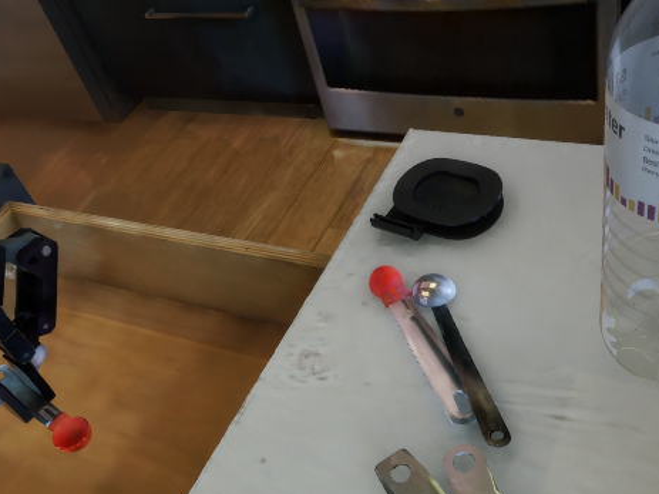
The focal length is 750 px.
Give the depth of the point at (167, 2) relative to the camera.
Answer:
79.3 inches
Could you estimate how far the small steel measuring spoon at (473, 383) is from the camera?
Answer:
13.5 inches
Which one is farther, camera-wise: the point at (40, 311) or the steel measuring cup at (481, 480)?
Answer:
the point at (40, 311)
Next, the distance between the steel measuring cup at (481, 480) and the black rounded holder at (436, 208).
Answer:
6.9 inches
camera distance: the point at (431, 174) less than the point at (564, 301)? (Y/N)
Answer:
N
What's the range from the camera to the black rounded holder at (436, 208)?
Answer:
16.7 inches
